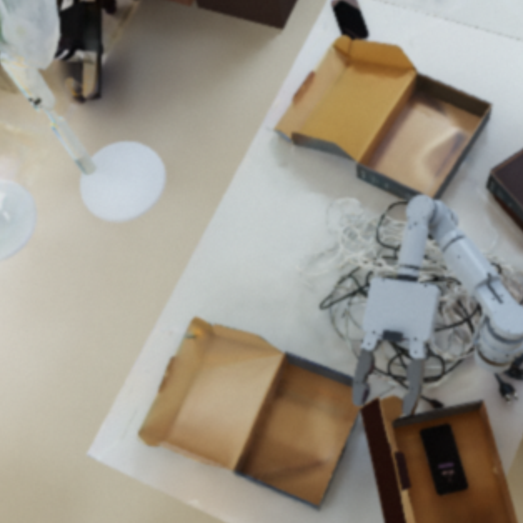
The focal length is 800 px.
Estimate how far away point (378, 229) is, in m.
2.185
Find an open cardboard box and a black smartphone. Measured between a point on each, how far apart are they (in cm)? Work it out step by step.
Open cardboard box: at (490, 507), depth ≈ 194.5 cm
Black smartphone: at (450, 468), depth ≈ 197.3 cm
Gap in the image plane ≈ 12.8 cm
Depth gap = 197.3 − 194.5 = 2.8 cm
Total distance = √(gap in the image plane² + depth gap²) = √(12.8² + 2.8²) = 13.1 cm
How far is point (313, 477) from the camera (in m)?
2.030
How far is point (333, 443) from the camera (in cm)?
204.6
